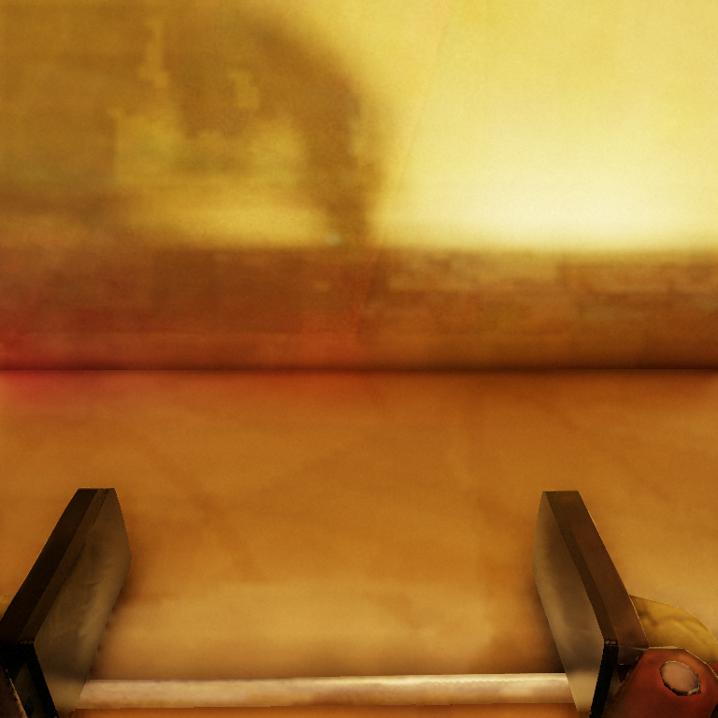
* **the surface at (315,241) range from camera:** 20.1 cm
* **the surface at (517,668) ↔ the surface at (196,554) distance:** 7.0 cm
* **est. distance the surface at (604,680) to the surface at (315,241):** 13.8 cm
* **camera-to-surface at (517,668) distance:** 12.2 cm
* **the surface at (196,554) depth:** 14.6 cm
